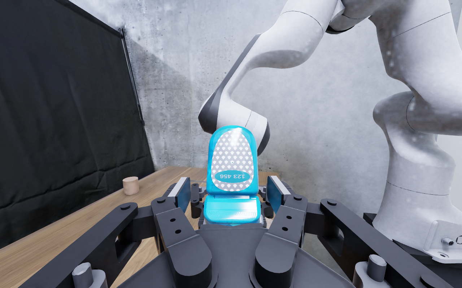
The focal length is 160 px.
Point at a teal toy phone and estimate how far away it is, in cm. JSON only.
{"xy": [231, 199], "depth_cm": 15.1}
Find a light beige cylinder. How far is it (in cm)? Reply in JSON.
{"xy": [131, 187], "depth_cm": 69.9}
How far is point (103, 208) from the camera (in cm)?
59.8
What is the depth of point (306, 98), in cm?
90.8
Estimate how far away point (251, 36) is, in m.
0.92
